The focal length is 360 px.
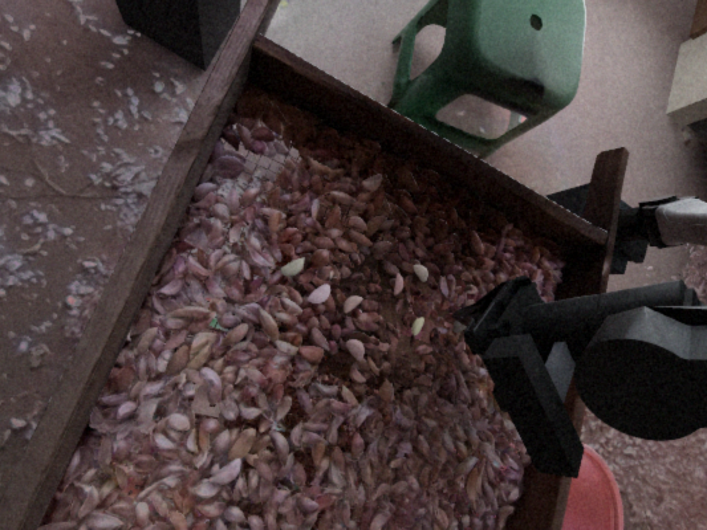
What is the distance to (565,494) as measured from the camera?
40.1 centimetres

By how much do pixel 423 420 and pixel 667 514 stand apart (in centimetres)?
110.3

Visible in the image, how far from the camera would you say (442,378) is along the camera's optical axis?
413 millimetres

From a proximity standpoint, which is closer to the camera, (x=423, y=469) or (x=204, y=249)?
(x=204, y=249)

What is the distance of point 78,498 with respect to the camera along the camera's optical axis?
0.985 feet

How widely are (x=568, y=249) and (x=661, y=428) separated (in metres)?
0.36

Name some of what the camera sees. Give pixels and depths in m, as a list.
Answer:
- brown wooden tray (39, 469): 0.242 m

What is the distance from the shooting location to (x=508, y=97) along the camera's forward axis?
1.952 feet

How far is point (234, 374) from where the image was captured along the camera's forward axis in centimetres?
33.7

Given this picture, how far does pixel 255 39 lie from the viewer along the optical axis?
0.996 feet

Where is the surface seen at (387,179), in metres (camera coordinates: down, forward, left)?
(-0.097, 0.407, -0.040)

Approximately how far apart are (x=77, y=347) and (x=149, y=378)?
82 millimetres

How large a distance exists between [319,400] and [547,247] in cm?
35.9

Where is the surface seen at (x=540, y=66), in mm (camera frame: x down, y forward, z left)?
(-323, 578, -304)

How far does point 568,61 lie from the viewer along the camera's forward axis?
23.72 inches

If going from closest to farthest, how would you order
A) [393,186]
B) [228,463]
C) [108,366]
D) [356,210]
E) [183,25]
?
1. [108,366]
2. [228,463]
3. [356,210]
4. [393,186]
5. [183,25]

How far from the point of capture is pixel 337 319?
0.38 m

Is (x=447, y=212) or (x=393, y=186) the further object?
(x=447, y=212)
